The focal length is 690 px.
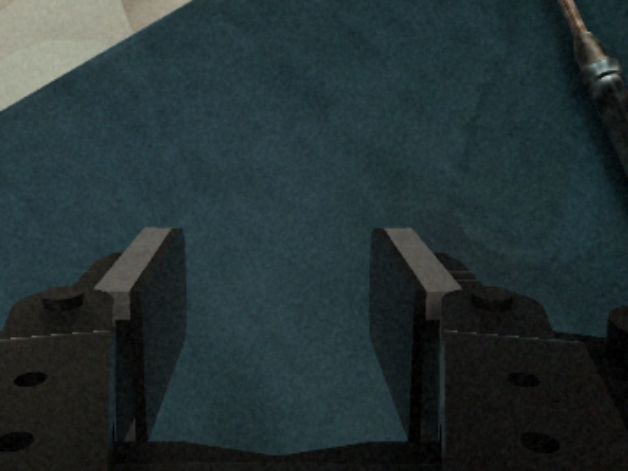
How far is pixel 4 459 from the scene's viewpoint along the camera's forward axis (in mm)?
43

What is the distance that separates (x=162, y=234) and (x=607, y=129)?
6.80 inches

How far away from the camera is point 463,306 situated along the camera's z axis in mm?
85

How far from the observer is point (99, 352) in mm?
59

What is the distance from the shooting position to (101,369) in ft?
0.18

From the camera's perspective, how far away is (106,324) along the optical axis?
0.08 m

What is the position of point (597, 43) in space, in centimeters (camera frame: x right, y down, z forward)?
(9.7, -6.6, 23.8)

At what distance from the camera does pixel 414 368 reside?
0.313ft

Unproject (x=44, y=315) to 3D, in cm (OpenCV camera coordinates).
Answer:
(-3.1, 0.9, 7.9)

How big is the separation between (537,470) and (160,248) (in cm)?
7.7

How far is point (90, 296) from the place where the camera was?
8.6cm

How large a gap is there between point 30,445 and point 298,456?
2.1 centimetres

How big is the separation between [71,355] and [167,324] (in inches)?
2.10

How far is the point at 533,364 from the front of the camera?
58 millimetres

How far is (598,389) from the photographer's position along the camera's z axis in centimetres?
5.4

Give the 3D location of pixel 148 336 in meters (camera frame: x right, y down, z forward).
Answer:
(-0.023, 0.014, 0.096)

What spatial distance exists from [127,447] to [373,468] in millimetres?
20
